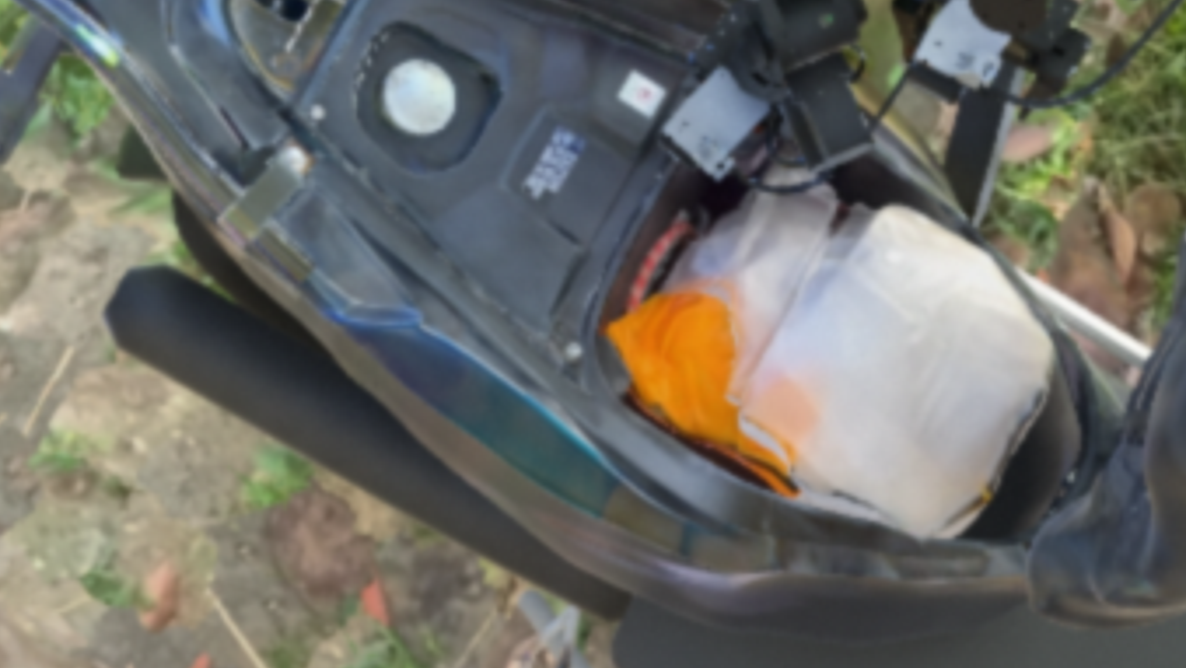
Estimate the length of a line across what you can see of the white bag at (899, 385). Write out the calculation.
True size: about 31.5 cm
Opposite edges: (741, 205), (993, 492)
Apparent size = sqrt((993 - 741)^2 + (492 - 205)^2) = 382 px
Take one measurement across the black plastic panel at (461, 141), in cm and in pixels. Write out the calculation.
True size: about 28.5 cm
Opposite edges: (315, 77), (632, 216)
Apparent size = sqrt((632 - 315)^2 + (216 - 77)^2) = 346 px
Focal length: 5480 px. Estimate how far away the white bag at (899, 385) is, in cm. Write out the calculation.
Depth = focal length * true size / apparent size = 5480 * 31.5 / 382 = 451.9 cm
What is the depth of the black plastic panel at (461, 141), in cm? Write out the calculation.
Depth = focal length * true size / apparent size = 5480 * 28.5 / 346 = 451.4 cm
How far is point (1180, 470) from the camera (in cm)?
385.3
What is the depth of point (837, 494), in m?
4.396
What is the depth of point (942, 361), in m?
4.394
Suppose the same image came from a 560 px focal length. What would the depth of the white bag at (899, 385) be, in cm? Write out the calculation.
Depth = focal length * true size / apparent size = 560 * 31.5 / 382 = 46.2 cm
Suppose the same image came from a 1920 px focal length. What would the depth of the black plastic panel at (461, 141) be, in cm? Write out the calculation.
Depth = focal length * true size / apparent size = 1920 * 28.5 / 346 = 158.2 cm
